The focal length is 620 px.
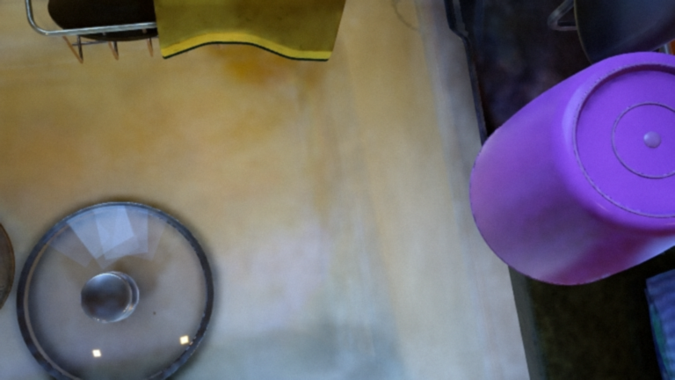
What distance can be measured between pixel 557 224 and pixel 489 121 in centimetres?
12.2

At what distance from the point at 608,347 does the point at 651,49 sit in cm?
17.0

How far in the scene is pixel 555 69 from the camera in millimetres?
316

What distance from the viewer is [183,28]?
1.164 feet

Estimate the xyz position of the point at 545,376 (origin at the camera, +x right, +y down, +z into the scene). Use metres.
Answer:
(0.104, 0.093, 0.309)

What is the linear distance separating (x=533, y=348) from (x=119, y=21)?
300mm

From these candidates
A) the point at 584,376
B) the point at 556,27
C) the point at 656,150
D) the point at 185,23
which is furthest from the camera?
the point at 185,23

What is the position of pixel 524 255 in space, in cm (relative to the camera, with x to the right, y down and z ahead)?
(6.9, 2.4, 22.9)

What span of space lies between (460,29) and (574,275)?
0.142m

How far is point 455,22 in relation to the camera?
310 mm

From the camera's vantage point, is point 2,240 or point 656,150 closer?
point 656,150

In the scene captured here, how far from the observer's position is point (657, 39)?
0.198 m

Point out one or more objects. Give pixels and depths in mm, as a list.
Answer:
- purple cup (538, 183): 189 mm
- glass pot lid (151, 308): 469 mm
- wire sink caddy (27, 3): 352 mm

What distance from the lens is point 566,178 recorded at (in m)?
0.174

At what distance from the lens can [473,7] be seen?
31.5cm

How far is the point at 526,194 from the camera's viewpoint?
19.9 cm

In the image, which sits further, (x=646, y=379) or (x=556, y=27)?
(x=646, y=379)

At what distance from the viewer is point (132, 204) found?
0.488m
